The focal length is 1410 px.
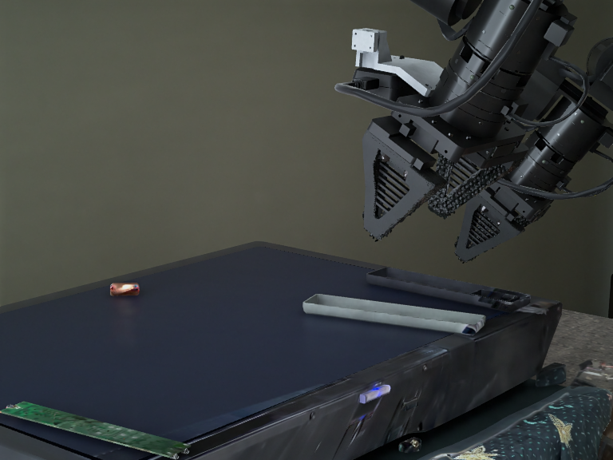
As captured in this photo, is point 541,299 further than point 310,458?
Yes

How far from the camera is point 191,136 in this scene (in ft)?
6.441

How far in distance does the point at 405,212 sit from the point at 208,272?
2.452 ft

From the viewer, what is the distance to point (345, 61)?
2253 millimetres

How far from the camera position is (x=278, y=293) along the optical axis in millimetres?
1650

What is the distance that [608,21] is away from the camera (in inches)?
121.59

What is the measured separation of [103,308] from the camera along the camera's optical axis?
157.2 centimetres

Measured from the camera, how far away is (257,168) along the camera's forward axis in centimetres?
210.0

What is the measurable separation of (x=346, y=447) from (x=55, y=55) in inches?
25.90

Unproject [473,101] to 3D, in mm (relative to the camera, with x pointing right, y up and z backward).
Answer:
(120, 92, -1007)

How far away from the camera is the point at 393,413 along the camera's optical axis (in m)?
1.405

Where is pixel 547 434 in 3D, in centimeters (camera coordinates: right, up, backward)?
(26.2, -22.2, -153.2)

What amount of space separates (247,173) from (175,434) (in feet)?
3.013

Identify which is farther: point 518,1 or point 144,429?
point 144,429

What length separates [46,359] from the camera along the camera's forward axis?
1.389m

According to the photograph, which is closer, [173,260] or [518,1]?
[518,1]

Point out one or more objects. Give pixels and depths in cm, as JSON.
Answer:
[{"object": "long dark gray tray", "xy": [502, 301], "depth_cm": 158.8}, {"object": "copper capacitor", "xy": [122, 286], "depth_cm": 162.3}, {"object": "long pale gray tray", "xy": [458, 324], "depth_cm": 149.8}]

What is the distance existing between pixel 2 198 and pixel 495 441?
0.651 m
